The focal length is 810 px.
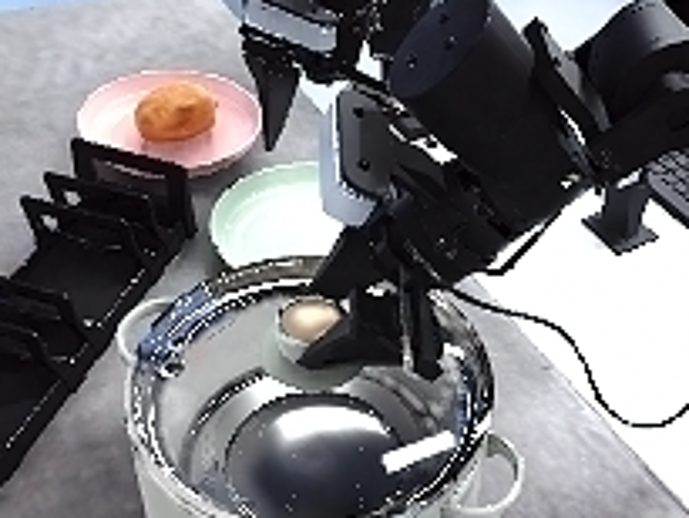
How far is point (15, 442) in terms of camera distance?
65.5 centimetres

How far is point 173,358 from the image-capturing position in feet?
1.757

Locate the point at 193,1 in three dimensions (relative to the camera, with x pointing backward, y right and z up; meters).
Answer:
(-1.252, -0.199, 0.345)

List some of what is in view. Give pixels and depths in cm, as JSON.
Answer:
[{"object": "black plate rack", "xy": [15, 381], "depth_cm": 71.5}, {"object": "potato", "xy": [186, 112], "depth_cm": 95.5}]

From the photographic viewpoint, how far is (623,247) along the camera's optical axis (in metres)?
0.851

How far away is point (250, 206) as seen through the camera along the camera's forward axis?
897 millimetres

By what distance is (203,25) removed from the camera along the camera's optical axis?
3.947 feet

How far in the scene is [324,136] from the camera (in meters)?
0.430

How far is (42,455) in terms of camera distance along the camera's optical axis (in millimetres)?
666

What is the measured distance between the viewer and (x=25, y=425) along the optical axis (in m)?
0.665

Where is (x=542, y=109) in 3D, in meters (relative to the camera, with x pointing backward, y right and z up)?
(-0.388, 0.094, 0.068)
